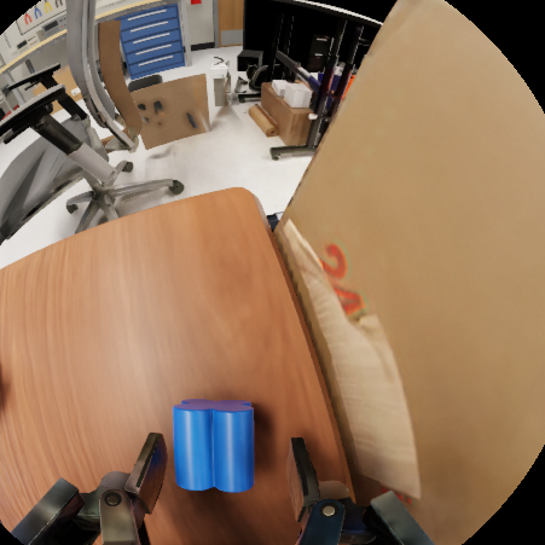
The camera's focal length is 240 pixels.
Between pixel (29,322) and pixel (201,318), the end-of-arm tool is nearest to pixel (201,318).
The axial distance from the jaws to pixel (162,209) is 3.2 inches.
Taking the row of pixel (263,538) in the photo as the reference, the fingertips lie above it.
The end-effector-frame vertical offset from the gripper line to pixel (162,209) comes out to 4.8 inches up.
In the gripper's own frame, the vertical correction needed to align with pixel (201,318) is 2.1 inches up.
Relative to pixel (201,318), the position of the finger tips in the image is lower.
